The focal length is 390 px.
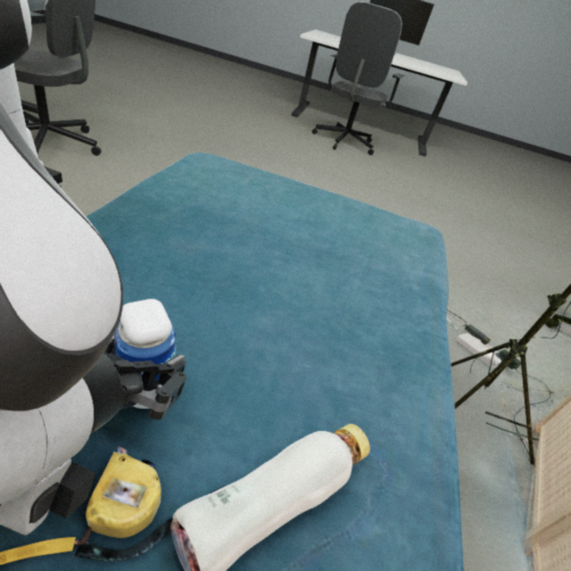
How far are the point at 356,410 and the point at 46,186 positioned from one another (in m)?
0.468

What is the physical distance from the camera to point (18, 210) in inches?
5.99

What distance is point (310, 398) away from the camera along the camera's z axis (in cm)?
53.7

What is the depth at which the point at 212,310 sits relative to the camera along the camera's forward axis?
0.625m

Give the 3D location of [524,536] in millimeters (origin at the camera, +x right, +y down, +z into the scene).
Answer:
(740, 778, 1223)

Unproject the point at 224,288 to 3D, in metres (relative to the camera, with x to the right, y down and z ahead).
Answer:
(-0.104, 0.005, 0.673)

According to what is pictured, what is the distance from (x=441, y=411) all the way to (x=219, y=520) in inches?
14.27

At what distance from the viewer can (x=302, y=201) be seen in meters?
0.992

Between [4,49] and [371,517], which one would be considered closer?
[4,49]

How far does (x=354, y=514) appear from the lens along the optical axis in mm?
432

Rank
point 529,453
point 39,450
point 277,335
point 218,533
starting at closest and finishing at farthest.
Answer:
point 39,450 → point 218,533 → point 277,335 → point 529,453

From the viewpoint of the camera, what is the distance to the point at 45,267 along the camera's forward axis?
15.5cm

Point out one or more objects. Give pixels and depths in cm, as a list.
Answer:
- white bottle (217, 533): 33.4 cm
- light stand (557, 302): 111.6 cm
- yellow tape measure (136, 488): 37.4 cm
- power strip (483, 345): 185.8 cm

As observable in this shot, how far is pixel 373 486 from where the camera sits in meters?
0.460

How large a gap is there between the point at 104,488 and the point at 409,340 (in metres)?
0.497

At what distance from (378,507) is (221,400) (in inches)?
8.72

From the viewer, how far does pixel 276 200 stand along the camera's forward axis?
965mm

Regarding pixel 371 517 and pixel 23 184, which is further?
pixel 371 517
